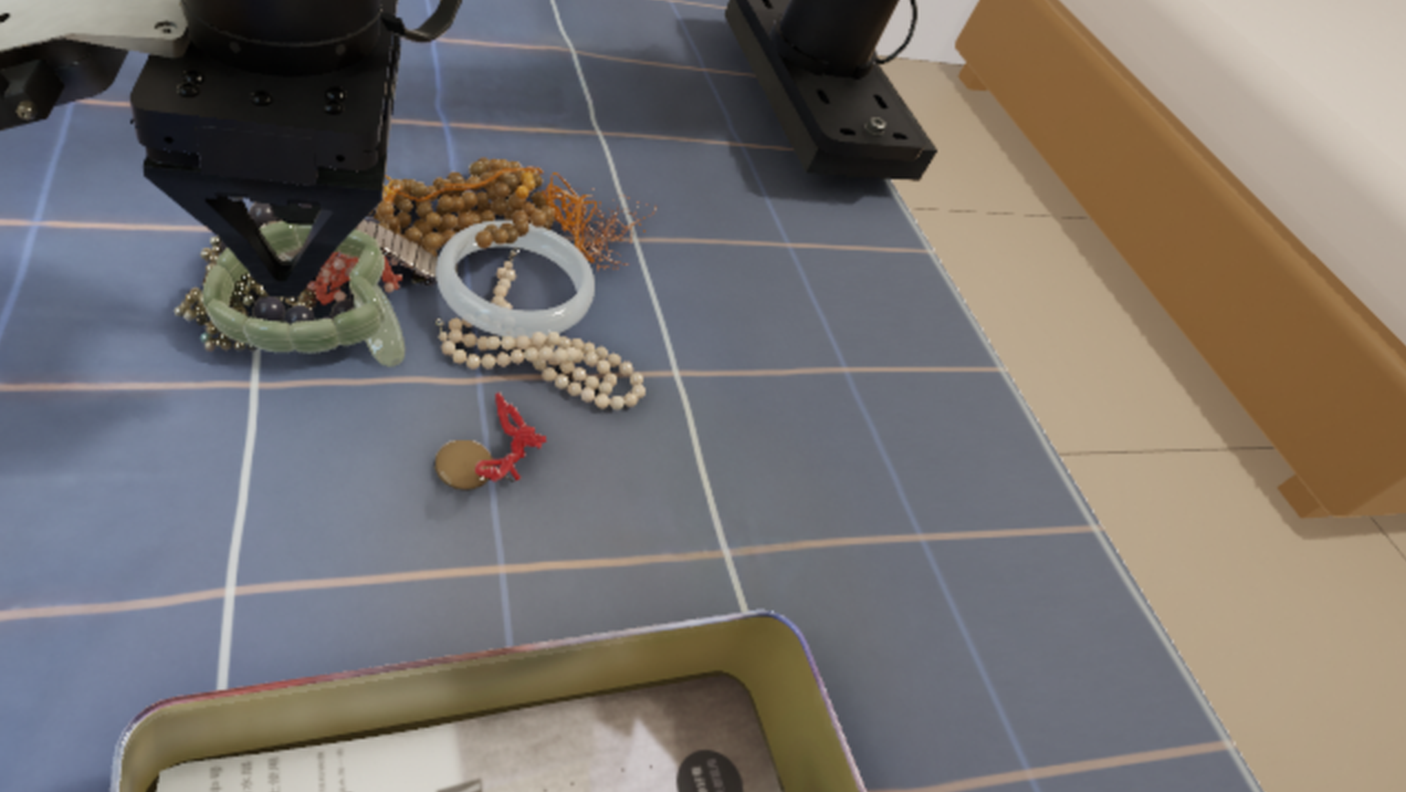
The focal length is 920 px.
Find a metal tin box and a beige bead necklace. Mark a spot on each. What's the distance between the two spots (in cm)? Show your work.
Metal tin box: pixel (834, 784), depth ≈ 28.4 cm
Beige bead necklace: pixel (575, 348), depth ≈ 41.9 cm
Offset in the image plane ≈ 14.9 cm
Depth offset = 41.9 - 28.4 = 13.5 cm
Distance = sqrt(offset in the image plane^2 + depth offset^2) = sqrt(14.9^2 + 13.5^2) = 20.1 cm
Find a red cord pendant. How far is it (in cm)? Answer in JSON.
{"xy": [460, 467], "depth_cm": 36.9}
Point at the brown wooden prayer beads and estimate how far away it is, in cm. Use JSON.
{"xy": [498, 180], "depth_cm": 47.0}
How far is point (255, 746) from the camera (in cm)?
28.4
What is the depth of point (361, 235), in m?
0.396
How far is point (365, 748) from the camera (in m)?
0.291
